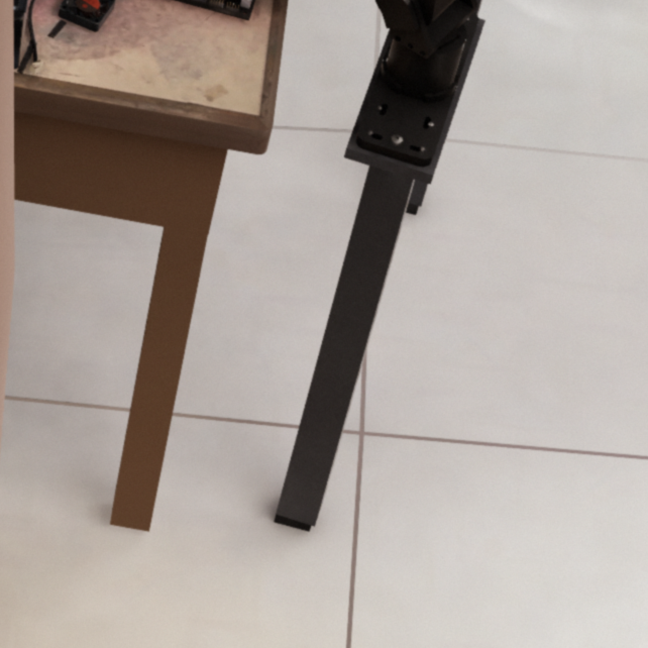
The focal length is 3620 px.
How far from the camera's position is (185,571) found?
11.997 ft

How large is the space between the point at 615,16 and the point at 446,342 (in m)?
0.55

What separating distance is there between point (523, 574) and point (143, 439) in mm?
425

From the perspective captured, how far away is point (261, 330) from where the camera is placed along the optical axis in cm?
387.2

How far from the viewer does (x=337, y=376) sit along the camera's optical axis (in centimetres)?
351.7

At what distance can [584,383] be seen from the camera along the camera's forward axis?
12.683ft

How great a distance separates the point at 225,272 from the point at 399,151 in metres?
0.78

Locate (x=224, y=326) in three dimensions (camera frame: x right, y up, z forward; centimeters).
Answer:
(-10.6, -0.3, 387.1)

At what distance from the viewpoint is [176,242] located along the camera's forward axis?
3.35m

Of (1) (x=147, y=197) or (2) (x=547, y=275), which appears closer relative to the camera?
(1) (x=147, y=197)

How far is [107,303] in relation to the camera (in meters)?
3.88

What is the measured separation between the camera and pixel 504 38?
4191 mm

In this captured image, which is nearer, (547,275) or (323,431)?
(323,431)

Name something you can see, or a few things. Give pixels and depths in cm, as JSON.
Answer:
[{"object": "small black cooling fan", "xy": [75, 13], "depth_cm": 323.9}]

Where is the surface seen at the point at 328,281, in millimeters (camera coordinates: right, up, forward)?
(5, 47, 3926)

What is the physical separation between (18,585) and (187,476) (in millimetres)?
224

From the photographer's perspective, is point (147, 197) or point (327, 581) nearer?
point (147, 197)

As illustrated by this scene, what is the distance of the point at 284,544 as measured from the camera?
3690 mm
